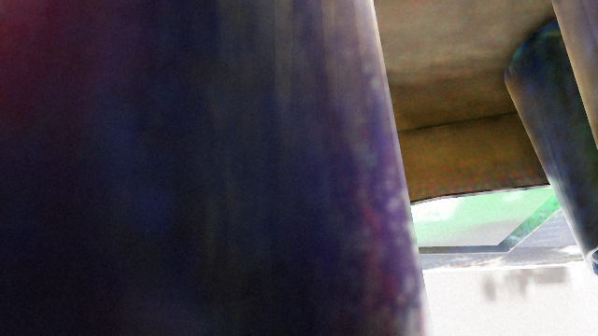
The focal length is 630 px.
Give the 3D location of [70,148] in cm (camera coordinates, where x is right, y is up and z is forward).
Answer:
(-2.4, 0.2, 6.8)

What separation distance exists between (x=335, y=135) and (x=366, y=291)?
0.020 meters

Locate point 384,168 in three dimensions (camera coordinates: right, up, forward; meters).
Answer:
(0.012, 0.000, 0.087)

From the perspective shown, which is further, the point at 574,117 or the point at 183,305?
the point at 574,117

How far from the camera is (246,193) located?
0.069 metres

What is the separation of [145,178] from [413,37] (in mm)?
284

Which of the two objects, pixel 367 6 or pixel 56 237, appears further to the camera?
pixel 367 6

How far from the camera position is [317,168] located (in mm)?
75

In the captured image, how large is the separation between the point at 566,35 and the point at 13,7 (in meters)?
0.189

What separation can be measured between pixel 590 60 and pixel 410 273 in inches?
5.76

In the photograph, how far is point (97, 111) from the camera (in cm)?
7.0

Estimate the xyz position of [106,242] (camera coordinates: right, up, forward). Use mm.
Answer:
(-19, -7, 64)

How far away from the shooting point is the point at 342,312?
0.224 feet

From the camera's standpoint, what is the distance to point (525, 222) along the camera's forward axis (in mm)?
1011

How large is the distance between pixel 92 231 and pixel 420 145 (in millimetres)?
370

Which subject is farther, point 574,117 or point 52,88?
point 574,117

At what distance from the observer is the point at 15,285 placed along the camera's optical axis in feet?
0.204

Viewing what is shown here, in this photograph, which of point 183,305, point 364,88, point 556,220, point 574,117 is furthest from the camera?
point 556,220

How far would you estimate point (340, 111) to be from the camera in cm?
8.3

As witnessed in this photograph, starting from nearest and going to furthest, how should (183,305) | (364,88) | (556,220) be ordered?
1. (183,305)
2. (364,88)
3. (556,220)

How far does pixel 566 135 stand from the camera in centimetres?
30.6

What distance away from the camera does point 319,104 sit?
3.16 inches
